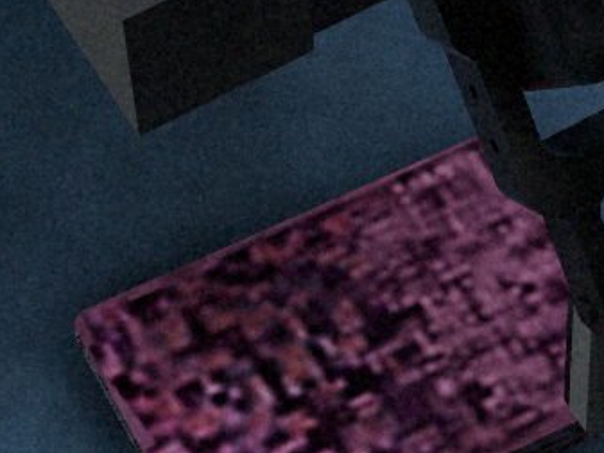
- farther from camera: the spot at pixel column 201, row 0 or the spot at pixel column 447, row 255?
- The spot at pixel column 447, row 255
- What's the camera's distance to the spot at pixel column 99, row 348 (centimetres)?
- 61.6 cm
- Along the viewing direction, how far away is the spot at pixel column 370, row 199 (centimetres)?
- 63.1 cm
- how far the spot at pixel column 319, row 301 from the spot at pixel column 524, row 128
Use centimetres.
- 11.5 cm
